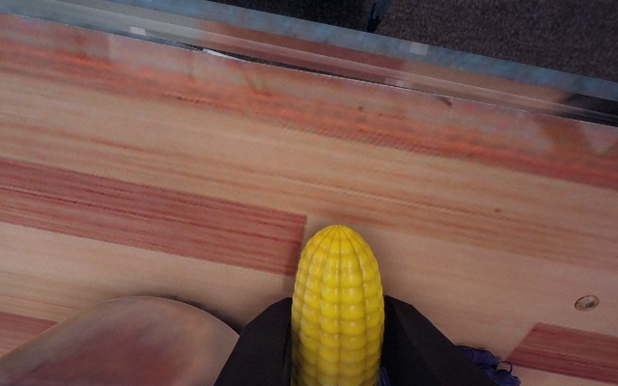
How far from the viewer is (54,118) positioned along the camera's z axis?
0.068m

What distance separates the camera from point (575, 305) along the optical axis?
0.082 m

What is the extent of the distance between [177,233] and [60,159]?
0.156 ft

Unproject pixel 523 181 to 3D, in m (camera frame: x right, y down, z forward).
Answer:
(0.071, -0.004, 0.067)

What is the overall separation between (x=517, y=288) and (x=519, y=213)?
3.5 centimetres

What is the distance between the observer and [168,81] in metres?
0.062

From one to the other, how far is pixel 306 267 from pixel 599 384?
16.3 cm

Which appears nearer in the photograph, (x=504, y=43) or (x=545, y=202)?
(x=545, y=202)

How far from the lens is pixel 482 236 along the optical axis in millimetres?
74

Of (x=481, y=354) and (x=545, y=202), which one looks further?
(x=481, y=354)

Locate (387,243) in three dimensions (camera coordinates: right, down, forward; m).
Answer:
(0.030, 0.020, 0.078)

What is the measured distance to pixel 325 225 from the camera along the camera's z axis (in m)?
0.076

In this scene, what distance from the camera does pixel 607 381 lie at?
9.7 centimetres

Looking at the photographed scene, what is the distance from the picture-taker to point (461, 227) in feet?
0.241

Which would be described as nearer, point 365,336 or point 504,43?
point 365,336

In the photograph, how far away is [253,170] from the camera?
0.071 metres

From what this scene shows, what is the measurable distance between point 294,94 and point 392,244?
0.211 feet
